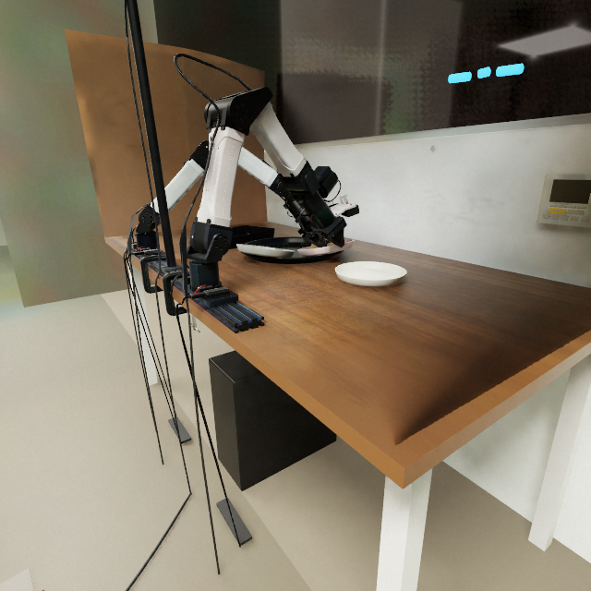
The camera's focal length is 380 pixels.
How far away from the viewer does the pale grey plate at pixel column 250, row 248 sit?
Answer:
It's roughly 1.109m from the lens.
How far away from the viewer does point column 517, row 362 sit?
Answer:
It's roughly 0.564m from the lens.
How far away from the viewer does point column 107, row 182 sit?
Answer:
It's roughly 1.608m from the lens.
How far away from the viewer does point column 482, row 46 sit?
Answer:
It's roughly 1.025m from the lens.
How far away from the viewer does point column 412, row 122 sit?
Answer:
It's roughly 1.250m from the lens.
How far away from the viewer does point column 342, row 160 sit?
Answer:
It's roughly 1.503m from the lens.
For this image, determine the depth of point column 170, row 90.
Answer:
About 1.637m.
